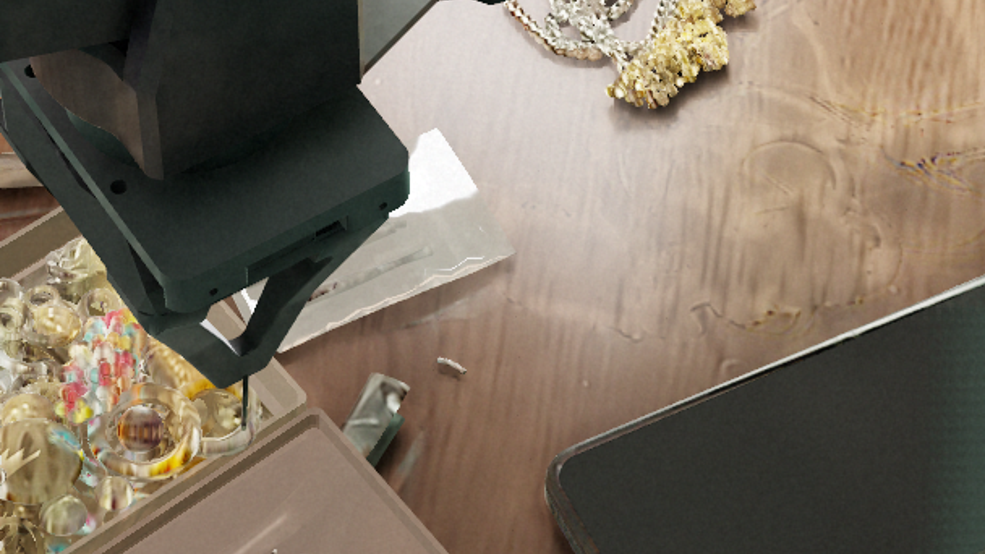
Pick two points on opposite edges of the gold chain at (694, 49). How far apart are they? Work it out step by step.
Real size ~ 2.0 cm
Opposite edges: (666, 26), (719, 69)
Apparent size = sqrt((719 - 666)**2 + (69 - 26)**2) = 68 px
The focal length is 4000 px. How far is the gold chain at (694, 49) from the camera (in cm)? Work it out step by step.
Distance = focal length * real size / apparent size = 4000 * 2.0 / 68 = 117.6 cm
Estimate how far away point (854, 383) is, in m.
1.033
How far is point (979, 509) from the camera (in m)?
1.011
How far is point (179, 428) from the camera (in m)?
1.004
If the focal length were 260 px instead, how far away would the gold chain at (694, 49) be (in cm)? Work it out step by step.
Distance = focal length * real size / apparent size = 260 * 2.0 / 68 = 7.6 cm
